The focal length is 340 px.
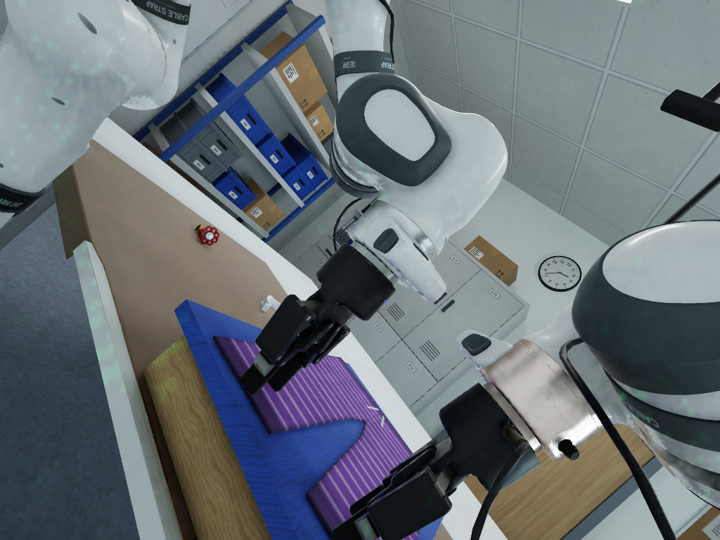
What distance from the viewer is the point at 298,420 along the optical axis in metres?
0.40

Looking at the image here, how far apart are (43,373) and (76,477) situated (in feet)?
1.25

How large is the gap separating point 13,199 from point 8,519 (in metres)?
0.91

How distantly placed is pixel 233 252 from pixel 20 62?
829 millimetres

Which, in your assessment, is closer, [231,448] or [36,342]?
[231,448]

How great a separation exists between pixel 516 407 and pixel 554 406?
0.085 ft

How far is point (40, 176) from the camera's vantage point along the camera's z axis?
1.354 ft

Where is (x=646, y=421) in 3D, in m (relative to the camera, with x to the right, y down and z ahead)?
(0.161, 0.085, 0.191)

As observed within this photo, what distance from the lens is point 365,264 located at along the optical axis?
1.071 feet

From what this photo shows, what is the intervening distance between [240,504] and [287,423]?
8.2 cm

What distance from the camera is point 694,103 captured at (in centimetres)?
57.4

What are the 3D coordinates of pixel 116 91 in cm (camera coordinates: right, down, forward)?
(-26.4, -19.3, 36.9)

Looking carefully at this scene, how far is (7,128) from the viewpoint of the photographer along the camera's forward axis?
1.194 feet

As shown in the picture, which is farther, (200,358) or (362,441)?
(362,441)

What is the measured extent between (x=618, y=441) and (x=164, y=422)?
400 mm

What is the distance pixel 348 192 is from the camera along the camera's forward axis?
17.66 inches

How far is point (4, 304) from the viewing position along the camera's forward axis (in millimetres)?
1212

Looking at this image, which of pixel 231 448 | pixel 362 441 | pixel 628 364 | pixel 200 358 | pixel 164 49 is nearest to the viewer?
pixel 628 364

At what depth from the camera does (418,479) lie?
9.36 inches

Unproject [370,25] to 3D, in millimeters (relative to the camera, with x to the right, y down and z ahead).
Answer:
(13, -288, 402)

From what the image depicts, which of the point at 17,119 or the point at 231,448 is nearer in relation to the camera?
the point at 231,448

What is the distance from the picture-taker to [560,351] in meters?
0.22

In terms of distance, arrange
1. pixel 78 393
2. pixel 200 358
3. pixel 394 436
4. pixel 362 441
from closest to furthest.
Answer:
pixel 200 358
pixel 362 441
pixel 394 436
pixel 78 393
